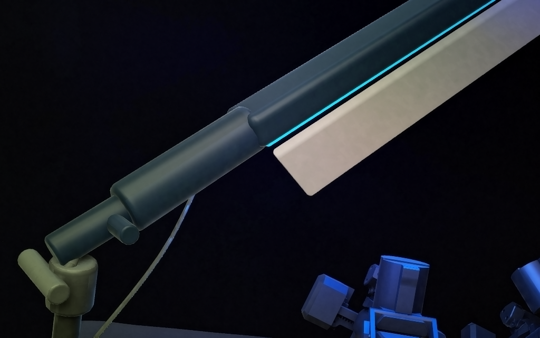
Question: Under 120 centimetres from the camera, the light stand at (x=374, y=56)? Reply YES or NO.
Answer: YES

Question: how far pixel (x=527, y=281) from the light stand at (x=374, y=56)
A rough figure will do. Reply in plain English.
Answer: ~49 centimetres

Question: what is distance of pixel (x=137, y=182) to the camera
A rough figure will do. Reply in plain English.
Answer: That's 59 centimetres.

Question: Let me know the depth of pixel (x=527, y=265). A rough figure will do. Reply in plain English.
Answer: It's about 101 centimetres away.

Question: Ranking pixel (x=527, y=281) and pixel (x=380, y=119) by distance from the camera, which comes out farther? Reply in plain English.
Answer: pixel (x=527, y=281)

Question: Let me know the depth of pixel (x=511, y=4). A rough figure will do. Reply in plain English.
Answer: I'd estimate 76 centimetres.

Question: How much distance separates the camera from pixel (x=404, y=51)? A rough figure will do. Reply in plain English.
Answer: Depth: 70 centimetres.

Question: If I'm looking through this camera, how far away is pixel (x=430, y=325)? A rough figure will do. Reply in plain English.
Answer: 83 centimetres or so.

